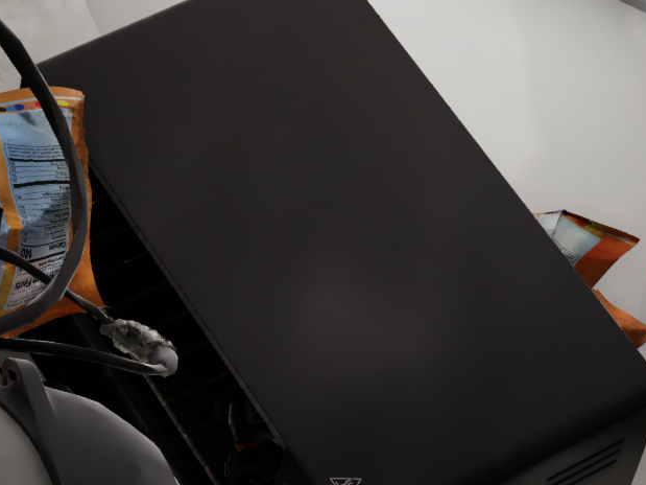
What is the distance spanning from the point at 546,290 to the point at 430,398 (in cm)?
9.8

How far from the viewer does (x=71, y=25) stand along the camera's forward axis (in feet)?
6.03

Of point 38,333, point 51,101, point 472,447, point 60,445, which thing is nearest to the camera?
point 60,445

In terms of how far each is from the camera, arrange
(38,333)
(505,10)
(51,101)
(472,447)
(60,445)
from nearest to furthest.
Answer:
1. (60,445)
2. (51,101)
3. (472,447)
4. (38,333)
5. (505,10)

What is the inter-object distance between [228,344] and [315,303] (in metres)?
0.06

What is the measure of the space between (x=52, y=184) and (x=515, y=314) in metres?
0.26

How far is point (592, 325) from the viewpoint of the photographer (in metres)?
1.50

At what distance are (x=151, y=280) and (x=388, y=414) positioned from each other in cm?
29.5

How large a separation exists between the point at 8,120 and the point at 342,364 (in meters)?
0.22

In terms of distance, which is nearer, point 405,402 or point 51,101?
point 51,101

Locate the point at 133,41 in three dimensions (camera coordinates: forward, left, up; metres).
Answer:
(1.580, 0.110, 0.116)

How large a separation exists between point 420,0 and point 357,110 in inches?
12.96

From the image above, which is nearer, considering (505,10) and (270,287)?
(270,287)

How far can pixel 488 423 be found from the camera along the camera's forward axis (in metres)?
1.46

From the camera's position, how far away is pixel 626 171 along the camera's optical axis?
181.5 centimetres

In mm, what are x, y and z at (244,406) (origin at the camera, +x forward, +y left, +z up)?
(1544, 44, -92)

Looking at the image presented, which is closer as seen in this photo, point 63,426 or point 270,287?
point 63,426

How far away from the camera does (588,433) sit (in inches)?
57.88

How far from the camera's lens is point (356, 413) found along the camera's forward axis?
4.778ft

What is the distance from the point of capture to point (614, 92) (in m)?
1.85

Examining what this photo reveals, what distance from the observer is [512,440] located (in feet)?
4.78

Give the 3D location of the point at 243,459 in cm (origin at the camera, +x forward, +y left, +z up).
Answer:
(153.9, 4.5, -12.2)

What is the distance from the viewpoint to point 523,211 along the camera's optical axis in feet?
5.05
